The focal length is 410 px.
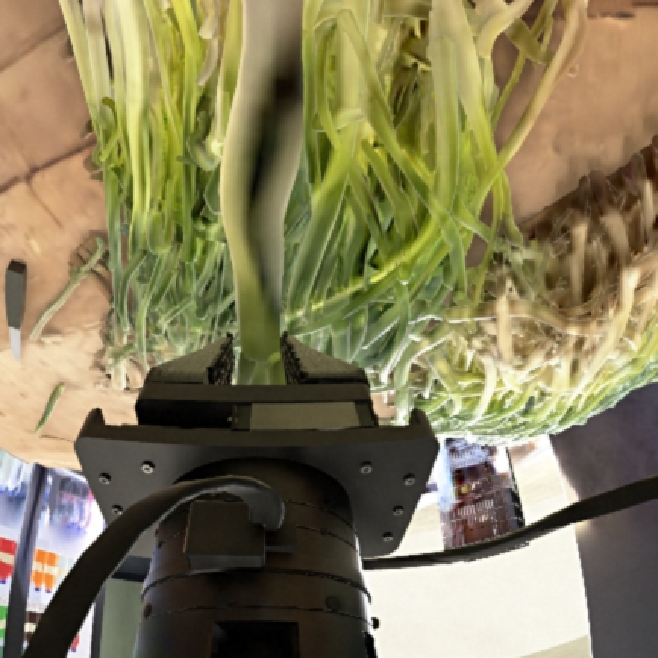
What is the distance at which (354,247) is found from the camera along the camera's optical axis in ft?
0.79

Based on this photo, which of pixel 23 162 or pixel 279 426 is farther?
pixel 23 162

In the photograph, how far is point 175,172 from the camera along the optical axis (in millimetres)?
195

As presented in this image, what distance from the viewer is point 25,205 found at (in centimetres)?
22.6

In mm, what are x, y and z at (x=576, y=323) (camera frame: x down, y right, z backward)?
(1, 186, -270)

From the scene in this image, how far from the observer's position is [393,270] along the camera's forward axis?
24.4 centimetres

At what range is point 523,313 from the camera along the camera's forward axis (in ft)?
0.89

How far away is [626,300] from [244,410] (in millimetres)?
277

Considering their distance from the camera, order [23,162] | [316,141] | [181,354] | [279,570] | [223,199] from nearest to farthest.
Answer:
[279,570] < [223,199] < [316,141] < [23,162] < [181,354]

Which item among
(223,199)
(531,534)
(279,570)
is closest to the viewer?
(279,570)

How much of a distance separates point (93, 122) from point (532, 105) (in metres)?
0.24

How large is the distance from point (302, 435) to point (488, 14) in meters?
0.21

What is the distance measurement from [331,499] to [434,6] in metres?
0.19

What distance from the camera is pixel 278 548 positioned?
3.04 inches

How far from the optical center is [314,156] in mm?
185

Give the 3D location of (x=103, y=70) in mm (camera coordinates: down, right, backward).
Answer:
(-124, -105, -147)

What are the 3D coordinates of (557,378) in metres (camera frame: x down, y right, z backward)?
(0.049, 0.209, -0.337)

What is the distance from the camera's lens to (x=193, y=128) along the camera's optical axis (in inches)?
6.79

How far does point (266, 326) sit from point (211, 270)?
4.60 inches

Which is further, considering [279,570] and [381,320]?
[381,320]

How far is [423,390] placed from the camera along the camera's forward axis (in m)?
0.41

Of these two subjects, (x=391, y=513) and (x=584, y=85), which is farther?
(x=584, y=85)

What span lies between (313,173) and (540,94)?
131 mm
